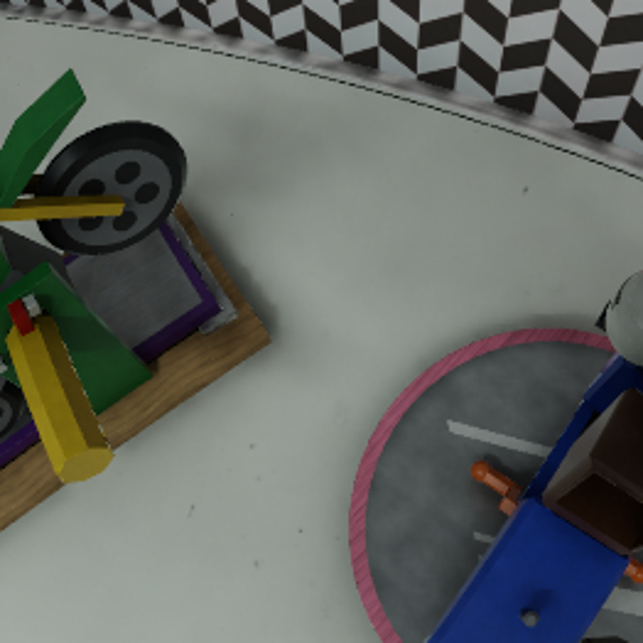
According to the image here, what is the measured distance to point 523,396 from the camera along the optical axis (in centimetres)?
23.6

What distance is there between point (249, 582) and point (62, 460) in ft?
0.35

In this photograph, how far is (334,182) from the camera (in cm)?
31.8

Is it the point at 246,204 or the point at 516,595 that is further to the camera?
the point at 246,204

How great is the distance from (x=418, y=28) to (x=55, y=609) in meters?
0.35

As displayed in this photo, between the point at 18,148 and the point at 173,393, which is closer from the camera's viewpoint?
the point at 18,148

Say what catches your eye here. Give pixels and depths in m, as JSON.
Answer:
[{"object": "scooter", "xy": [553, 560], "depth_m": 0.167}, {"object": "yellow octagonal cylinder", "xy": [57, 374], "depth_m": 0.183}, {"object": "helmet", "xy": [634, 327], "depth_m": 0.125}, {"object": "dirt bike", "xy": [116, 177], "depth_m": 0.191}]

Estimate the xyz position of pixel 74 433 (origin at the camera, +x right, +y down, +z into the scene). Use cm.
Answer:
(-7.2, 3.1, 17.3)

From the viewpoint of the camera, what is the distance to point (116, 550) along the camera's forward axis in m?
0.25

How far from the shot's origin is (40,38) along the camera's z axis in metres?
0.41

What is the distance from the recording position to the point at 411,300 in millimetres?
286

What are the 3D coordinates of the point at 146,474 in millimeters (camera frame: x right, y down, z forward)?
(-78, 66, 267)

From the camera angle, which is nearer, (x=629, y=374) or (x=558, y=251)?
(x=629, y=374)

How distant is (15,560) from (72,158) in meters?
0.19

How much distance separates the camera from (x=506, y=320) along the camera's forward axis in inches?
10.87

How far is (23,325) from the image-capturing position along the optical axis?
18.5 cm

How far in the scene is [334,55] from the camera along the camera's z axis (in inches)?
15.10

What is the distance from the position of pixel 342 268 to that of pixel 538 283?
3.63 inches
